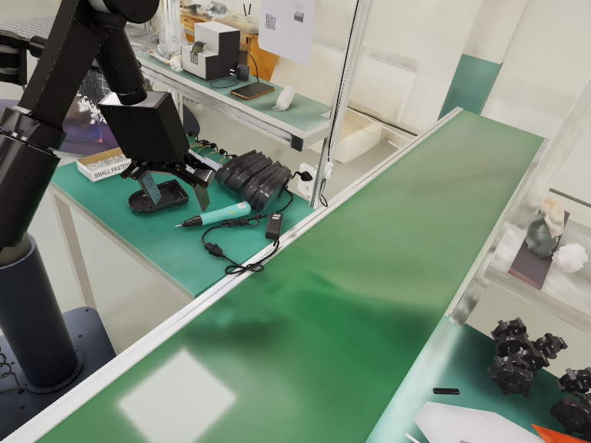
Question: The white black blocky machine at column 211, row 54 or the green conveyor belt at column 437, row 202: which one is nearer the camera?
Answer: The white black blocky machine

Question: Compute the depth of the teal electric screwdriver at column 195, row 220 in camera coordinates.
Answer: About 1.226 metres

Question: Pixel column 362, row 361 is how far from the camera?
Answer: About 0.949 metres

Question: For this image, determine the depth of pixel column 323, row 366.
Answer: About 0.926 metres

Question: Compared with pixel column 131, row 121, is pixel column 38, row 319 closer to the camera? Write 1 for yes and 0 for no.
Answer: 0

Question: Compute the depth of pixel column 345, row 305 in camera coordinates.
Answer: About 1.082 metres

Question: pixel column 346, row 251 further from lens than pixel column 31, row 251
Write 1 for yes and 0 for no.
Answer: 1

Question: I'm wondering how far pixel column 345, row 305 is from pixel column 131, row 121.
Answer: About 0.750 metres

